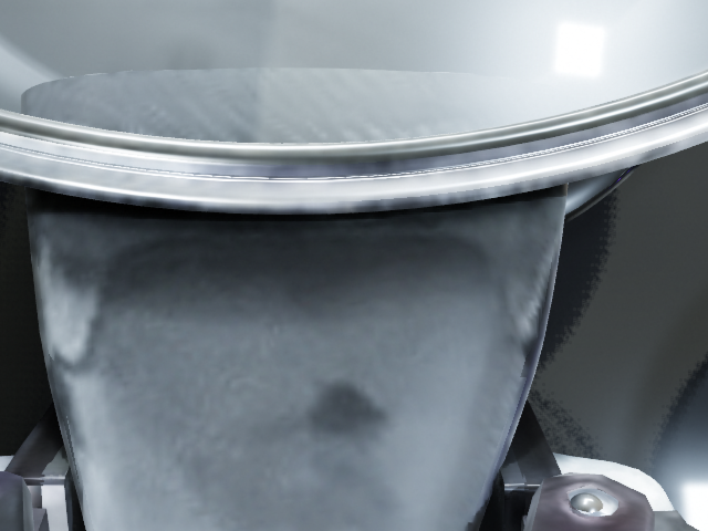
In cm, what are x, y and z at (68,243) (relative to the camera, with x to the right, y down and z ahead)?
(-3.4, -0.3, 10.7)

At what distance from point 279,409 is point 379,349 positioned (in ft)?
0.042

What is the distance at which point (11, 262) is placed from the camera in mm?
253

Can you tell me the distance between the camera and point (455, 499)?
9.8 cm

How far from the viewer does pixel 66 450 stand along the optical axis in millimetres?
102

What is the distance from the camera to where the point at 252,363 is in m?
0.101

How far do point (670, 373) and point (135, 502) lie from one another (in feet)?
0.611

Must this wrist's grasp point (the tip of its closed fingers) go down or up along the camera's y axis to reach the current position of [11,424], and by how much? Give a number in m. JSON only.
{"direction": "down", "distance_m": 0.020}

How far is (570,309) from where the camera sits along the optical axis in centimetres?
25.3

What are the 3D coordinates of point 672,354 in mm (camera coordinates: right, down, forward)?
(85, 24, 250)

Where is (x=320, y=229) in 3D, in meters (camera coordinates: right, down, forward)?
(-0.004, -0.004, 0.106)

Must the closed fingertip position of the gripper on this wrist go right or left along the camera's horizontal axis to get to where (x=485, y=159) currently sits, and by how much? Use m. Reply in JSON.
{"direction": "right", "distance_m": 0.023}

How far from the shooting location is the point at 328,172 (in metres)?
0.103

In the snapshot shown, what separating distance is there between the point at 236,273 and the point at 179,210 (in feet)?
0.034

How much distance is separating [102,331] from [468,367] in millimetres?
41

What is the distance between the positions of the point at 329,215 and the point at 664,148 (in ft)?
0.129

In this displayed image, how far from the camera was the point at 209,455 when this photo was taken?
0.318 feet

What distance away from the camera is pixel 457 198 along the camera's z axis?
0.104 metres

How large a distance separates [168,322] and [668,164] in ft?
0.662

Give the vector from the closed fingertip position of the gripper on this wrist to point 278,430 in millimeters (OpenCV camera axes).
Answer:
(0, -4, -42)

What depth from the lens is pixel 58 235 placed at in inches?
4.25

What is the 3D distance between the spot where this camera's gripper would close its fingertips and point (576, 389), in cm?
12.6
